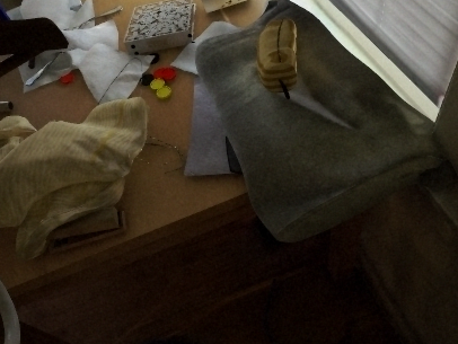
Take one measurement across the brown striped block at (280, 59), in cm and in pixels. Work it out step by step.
True span ≈ 6.1 cm
Edge pixels: (257, 59), (295, 59)
Span in the image = 295 - 257 = 38 px
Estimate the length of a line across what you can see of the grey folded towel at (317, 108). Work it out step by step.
True span ≈ 26.5 cm
Edge pixels: (231, 144), (384, 81)
Span in the image = sqrt((384 - 231)^2 + (144 - 81)^2) = 165 px
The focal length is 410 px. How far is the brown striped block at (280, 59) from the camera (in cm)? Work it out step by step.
Distance from the camera = focal length * true span / span in the image = 410 * 6.1 / 38 = 65.8 cm
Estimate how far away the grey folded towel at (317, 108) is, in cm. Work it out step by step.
Distance from the camera = focal length * true span / span in the image = 410 * 26.5 / 165 = 65.8 cm
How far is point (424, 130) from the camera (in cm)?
61.5
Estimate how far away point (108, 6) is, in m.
1.11
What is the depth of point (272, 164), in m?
0.65
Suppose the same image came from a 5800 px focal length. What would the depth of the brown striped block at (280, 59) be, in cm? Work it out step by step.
Distance from the camera = focal length * true span / span in the image = 5800 * 6.1 / 38 = 931.1 cm
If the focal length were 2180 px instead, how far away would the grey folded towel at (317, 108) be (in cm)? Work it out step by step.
Distance from the camera = focal length * true span / span in the image = 2180 * 26.5 / 165 = 350.1 cm
